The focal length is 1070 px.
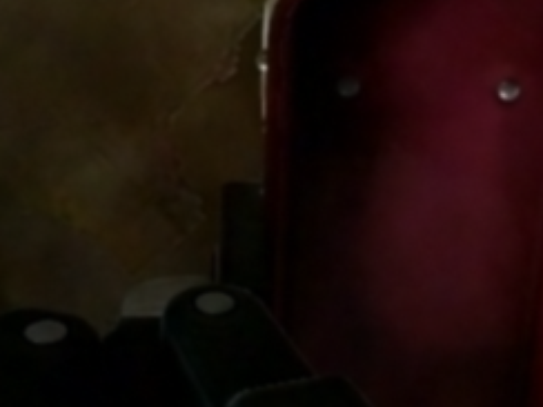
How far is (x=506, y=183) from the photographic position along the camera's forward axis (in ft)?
0.550

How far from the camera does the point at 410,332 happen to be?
0.584ft

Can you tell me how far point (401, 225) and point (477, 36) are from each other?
3.2 centimetres

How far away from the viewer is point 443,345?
0.179 m

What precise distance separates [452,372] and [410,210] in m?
0.031

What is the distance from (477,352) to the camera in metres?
0.180

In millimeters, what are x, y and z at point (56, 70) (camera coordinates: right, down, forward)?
(-36, -22, 177)

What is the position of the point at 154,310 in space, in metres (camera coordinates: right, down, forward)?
(-0.014, 0.013, 0.131)

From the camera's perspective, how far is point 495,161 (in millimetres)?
166

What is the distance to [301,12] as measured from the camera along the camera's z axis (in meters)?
0.155

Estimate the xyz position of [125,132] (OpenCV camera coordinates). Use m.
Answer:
(-0.026, -0.013, 0.189)

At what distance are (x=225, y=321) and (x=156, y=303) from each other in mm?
17

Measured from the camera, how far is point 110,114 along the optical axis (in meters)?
0.186

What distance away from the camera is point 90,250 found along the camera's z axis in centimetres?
19.3

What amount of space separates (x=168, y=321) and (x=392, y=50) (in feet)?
0.198

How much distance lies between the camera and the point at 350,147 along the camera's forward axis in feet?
0.539
